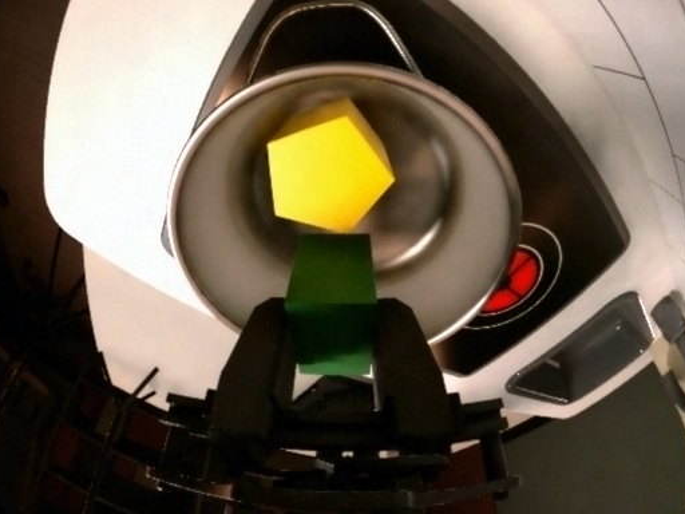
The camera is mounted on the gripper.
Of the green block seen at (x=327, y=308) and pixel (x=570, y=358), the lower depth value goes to the green block seen at (x=327, y=308).
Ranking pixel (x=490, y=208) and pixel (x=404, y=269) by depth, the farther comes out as pixel (x=404, y=269).
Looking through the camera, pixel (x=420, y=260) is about 151 mm away.
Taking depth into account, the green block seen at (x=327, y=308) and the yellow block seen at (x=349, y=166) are 41 mm apart.
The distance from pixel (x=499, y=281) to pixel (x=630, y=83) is 113 mm.
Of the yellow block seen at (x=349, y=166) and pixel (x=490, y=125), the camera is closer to the yellow block seen at (x=349, y=166).
